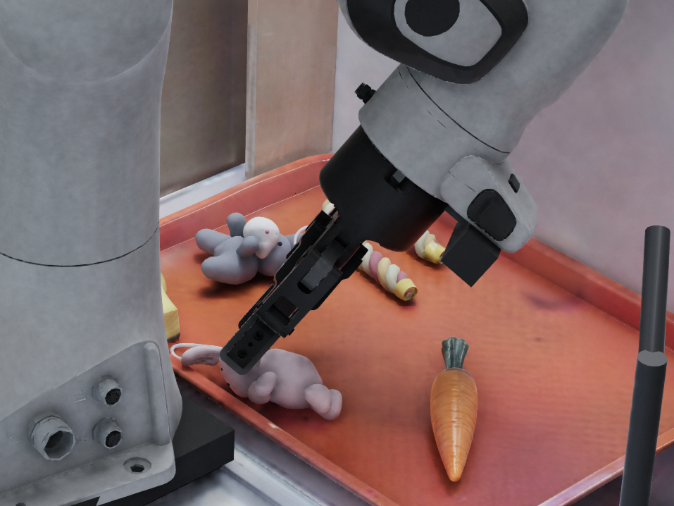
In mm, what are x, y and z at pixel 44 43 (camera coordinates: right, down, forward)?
(-151, -108, 1387)

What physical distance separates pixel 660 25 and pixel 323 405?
1.070 ft

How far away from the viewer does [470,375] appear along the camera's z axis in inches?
67.26

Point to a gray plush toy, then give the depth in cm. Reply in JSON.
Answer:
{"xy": [236, 253], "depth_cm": 182.3}

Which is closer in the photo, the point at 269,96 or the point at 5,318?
the point at 5,318

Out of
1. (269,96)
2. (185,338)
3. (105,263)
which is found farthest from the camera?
(269,96)

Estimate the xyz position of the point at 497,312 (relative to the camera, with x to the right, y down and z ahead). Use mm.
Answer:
(109, 40, 1822)

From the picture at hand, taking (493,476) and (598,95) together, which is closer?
(493,476)

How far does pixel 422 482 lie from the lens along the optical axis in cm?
165.2

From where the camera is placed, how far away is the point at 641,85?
5.751 ft

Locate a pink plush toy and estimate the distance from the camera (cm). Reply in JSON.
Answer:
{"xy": [294, 379], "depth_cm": 170.2}

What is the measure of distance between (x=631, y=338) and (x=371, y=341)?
0.176 metres

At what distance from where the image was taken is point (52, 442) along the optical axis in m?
1.562

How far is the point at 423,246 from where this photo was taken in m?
1.871

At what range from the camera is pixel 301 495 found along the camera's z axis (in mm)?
1648

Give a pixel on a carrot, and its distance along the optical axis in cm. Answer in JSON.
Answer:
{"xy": [454, 425], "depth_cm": 166.3}

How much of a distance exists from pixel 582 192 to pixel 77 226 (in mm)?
437

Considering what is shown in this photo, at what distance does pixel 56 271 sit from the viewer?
1.541 meters

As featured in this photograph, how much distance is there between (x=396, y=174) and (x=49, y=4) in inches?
13.18

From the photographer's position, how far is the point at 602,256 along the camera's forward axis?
183.5cm
